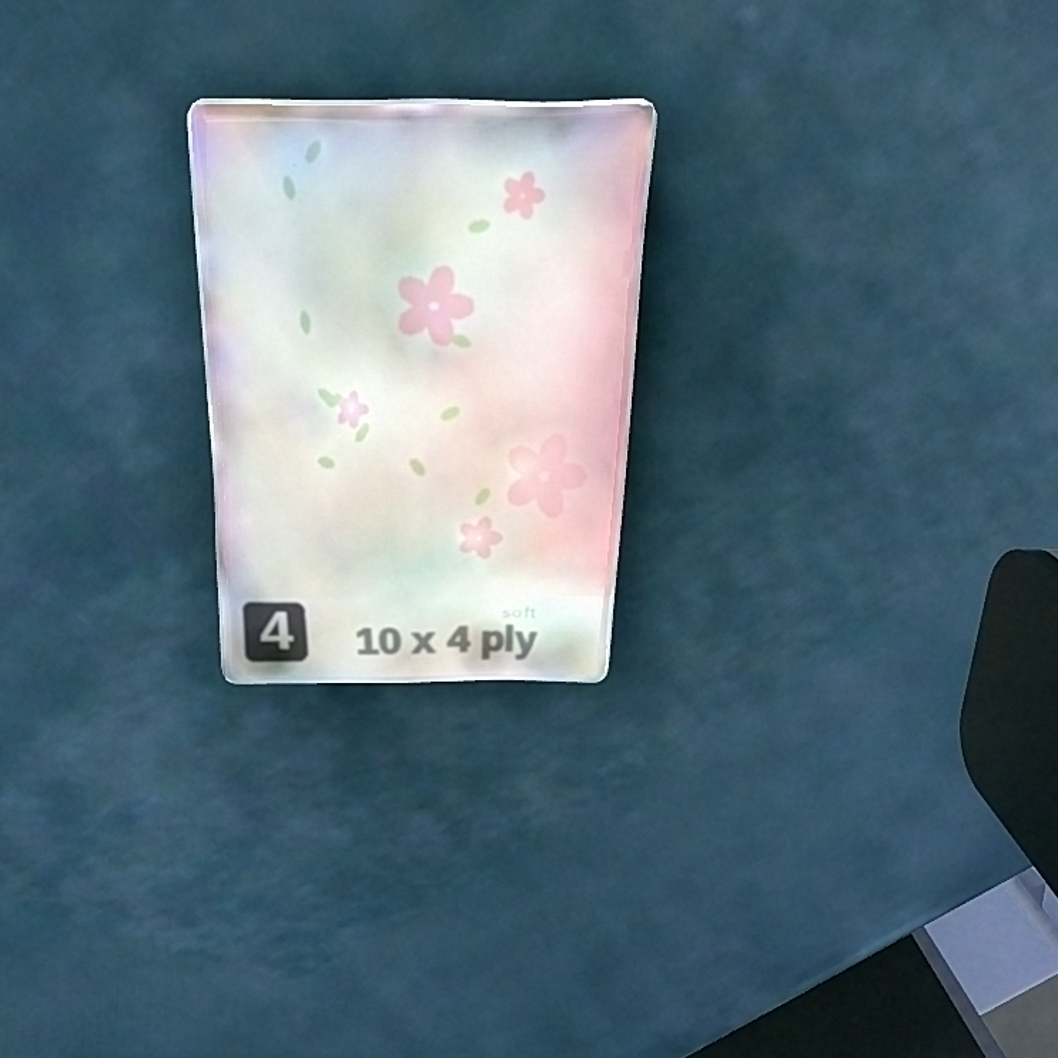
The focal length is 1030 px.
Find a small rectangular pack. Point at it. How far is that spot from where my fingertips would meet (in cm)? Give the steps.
Where the fingertips would meet: pixel (473, 617), depth: about 9.3 cm
Small rectangular pack: pixel (458, 285), depth: about 11.8 cm
Ahead = object depth - fingertip depth = 11.8 - 9.3 = 2.5 cm
Right of the fingertips: about -0.1 cm
Down from the fingertips: about -3.6 cm
Straight-line distance = sqrt(ahead^2 + right^2 + down^2) = sqrt(2.5^2 + (-0.1)^2 + (-3.6)^2) = 4.4 cm
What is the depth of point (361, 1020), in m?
0.19
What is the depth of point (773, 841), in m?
0.18
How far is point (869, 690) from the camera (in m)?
0.17
